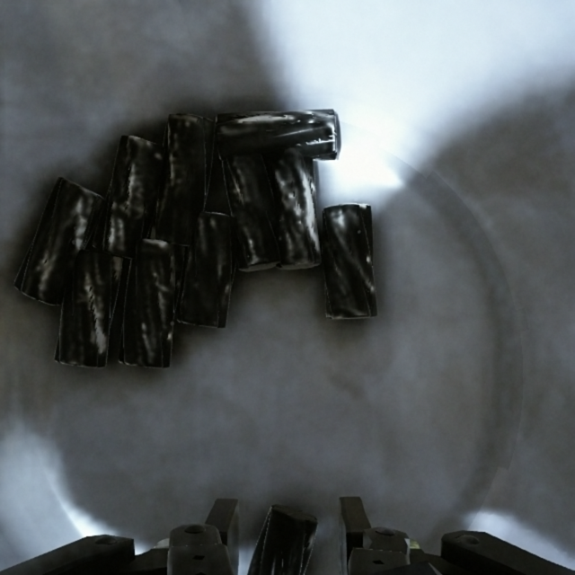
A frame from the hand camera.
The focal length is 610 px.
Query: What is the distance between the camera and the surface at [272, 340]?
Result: roughly 21.5 cm
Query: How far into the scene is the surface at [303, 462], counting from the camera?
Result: roughly 21.1 cm
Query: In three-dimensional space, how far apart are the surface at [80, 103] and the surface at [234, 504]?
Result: roughly 13.1 cm
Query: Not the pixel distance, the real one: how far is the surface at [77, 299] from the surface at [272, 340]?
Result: roughly 6.8 cm
